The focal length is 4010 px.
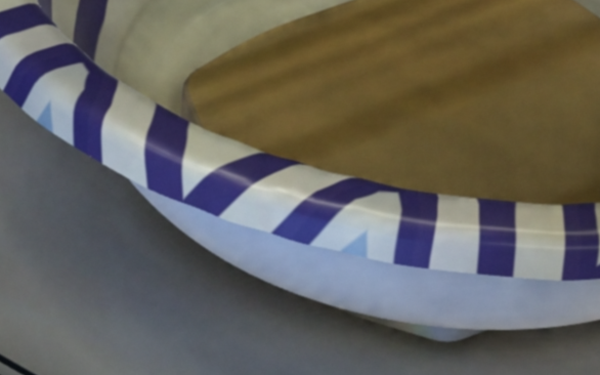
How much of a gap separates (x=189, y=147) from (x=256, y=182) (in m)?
0.011

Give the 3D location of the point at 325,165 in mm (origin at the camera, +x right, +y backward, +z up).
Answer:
(4, -560, 3)

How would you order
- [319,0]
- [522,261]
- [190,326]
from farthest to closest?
[319,0] > [190,326] > [522,261]

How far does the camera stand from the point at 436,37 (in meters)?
0.588

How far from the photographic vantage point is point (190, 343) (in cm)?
54.2

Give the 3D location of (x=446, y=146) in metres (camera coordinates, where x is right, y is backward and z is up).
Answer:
(0.021, -0.566, 0.006)

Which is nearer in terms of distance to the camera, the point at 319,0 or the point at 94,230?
the point at 94,230

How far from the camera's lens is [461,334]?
544mm

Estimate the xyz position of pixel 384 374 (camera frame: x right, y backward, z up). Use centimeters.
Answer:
(1.1, -54.0, -2.5)

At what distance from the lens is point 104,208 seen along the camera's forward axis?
1.852ft

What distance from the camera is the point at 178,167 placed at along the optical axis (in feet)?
1.668

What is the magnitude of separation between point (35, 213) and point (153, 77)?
34 mm

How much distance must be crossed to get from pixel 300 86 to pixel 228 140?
0.213ft

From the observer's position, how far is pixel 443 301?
1.743ft

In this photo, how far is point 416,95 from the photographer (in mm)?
576

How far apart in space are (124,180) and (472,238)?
3.30 inches

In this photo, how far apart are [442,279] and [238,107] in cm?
5.7

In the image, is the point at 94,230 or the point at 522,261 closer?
the point at 522,261

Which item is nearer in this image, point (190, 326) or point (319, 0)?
point (190, 326)

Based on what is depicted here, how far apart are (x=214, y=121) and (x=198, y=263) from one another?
2.3 cm

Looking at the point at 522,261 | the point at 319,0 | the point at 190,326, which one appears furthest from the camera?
the point at 319,0

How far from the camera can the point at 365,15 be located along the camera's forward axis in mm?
591

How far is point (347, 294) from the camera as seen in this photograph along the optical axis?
0.535 metres
